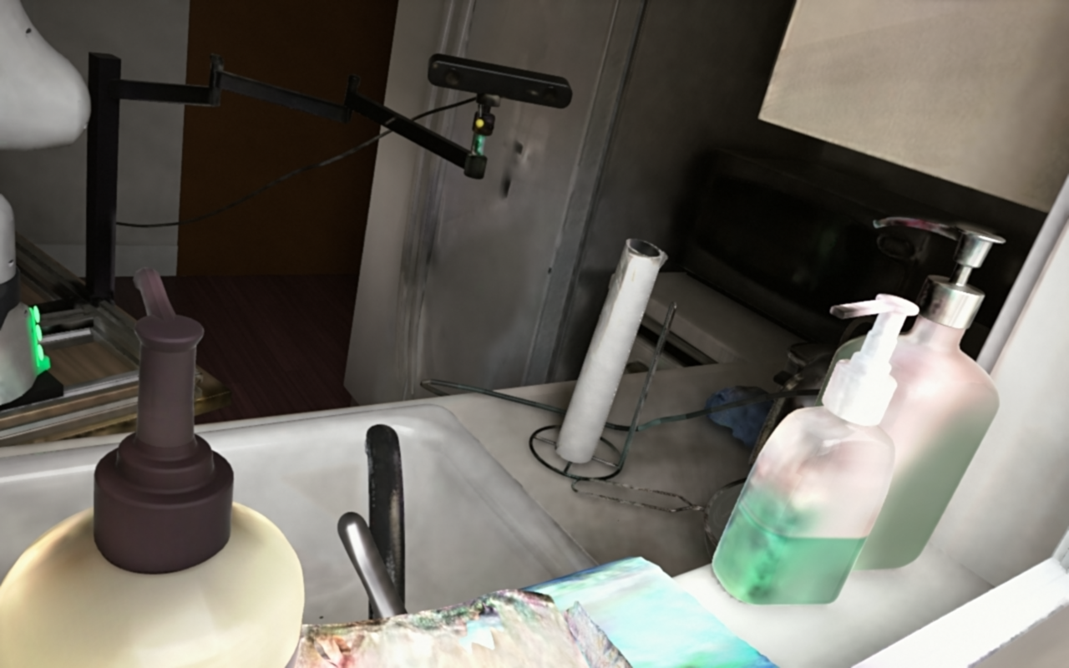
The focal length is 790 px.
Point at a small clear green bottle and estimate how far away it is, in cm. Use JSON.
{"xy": [789, 498], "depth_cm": 38.2}
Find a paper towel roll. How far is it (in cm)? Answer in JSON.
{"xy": [576, 436], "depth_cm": 97.9}
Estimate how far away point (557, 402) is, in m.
1.145
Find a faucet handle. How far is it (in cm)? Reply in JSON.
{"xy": [374, 574], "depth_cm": 49.5}
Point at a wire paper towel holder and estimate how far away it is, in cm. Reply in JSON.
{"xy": [636, 413], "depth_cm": 98.0}
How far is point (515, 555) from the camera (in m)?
0.835
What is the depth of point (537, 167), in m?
1.709
